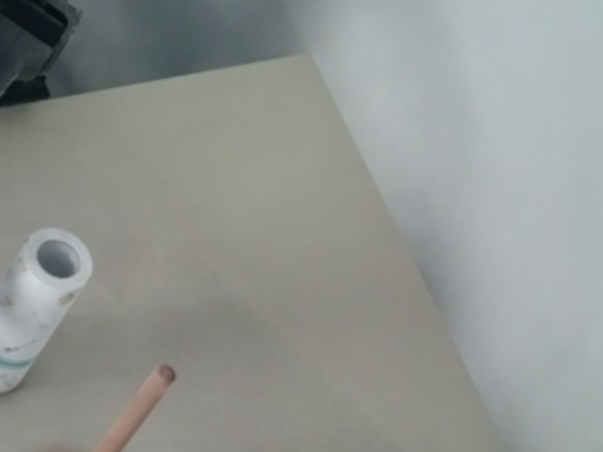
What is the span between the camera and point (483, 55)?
478.4 cm

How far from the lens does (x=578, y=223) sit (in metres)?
4.689

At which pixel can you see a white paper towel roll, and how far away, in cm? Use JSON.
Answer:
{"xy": [39, 273], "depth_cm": 443.2}

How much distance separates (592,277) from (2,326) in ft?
2.290

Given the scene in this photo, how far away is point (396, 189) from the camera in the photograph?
4986 millimetres

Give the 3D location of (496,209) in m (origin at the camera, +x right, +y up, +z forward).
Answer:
(0.233, 0.020, 4.818)

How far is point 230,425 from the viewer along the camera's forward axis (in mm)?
4740

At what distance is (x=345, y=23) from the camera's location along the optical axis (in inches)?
197.33

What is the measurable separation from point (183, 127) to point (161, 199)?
0.118 meters

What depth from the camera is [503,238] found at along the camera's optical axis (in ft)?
15.806

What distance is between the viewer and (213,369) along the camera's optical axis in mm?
4771

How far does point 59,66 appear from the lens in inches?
220.98

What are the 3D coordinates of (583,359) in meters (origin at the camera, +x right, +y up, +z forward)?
(0.330, -0.156, 4.729)

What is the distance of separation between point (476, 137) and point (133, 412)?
2.179 feet

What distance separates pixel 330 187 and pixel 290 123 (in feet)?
0.322
